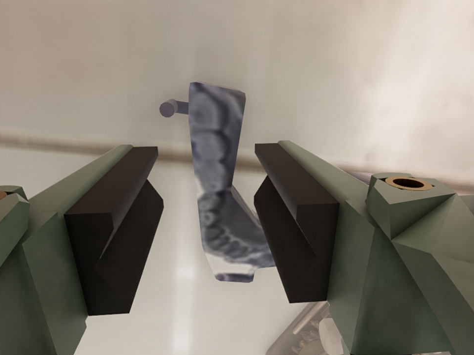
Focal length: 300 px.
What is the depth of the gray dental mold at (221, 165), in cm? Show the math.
True size ≈ 7.0 cm
Edge pixels: (195, 81), (255, 270)
Size in the image = sqrt((255 - 195)^2 + (270 - 81)^2) = 198 px
Distance from the camera = focal length * true size / size in the image = 300 * 7.0 / 198 = 10.6 cm
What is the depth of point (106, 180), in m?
0.06
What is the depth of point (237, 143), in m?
0.10
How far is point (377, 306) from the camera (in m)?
0.04
